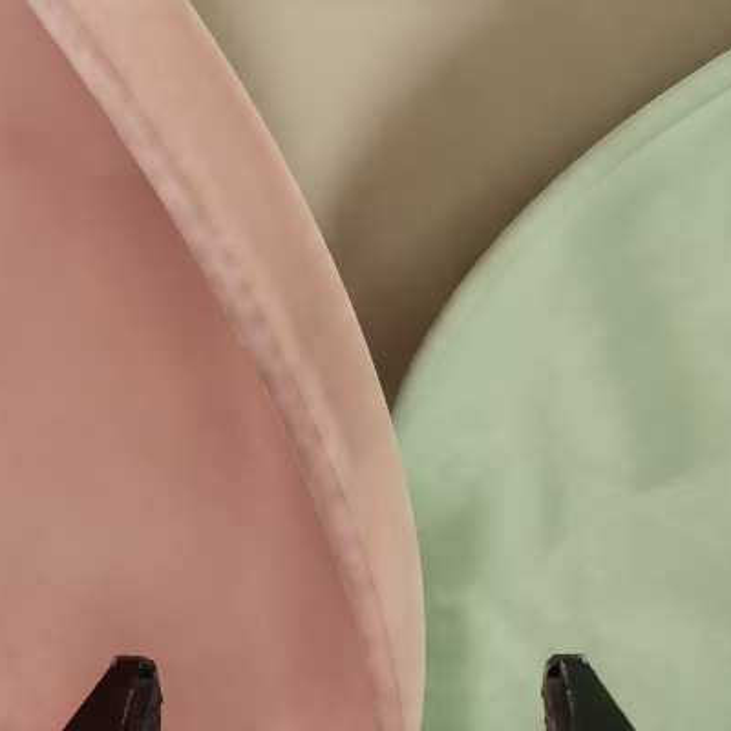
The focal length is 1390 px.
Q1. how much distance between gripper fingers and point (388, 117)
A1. I estimate 6 cm.

